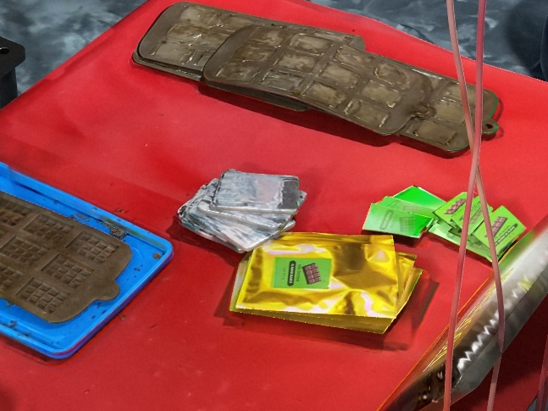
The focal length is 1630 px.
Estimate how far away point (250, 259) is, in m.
1.367
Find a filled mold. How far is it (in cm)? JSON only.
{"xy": [396, 86], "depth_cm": 154.7}
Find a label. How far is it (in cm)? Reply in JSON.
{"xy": [401, 219], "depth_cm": 141.0}
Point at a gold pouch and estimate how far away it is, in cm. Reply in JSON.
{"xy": [293, 285], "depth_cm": 132.5}
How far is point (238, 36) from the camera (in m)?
1.612
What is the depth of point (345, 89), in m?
1.534
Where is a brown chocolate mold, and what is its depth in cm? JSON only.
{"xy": [58, 272], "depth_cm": 135.4}
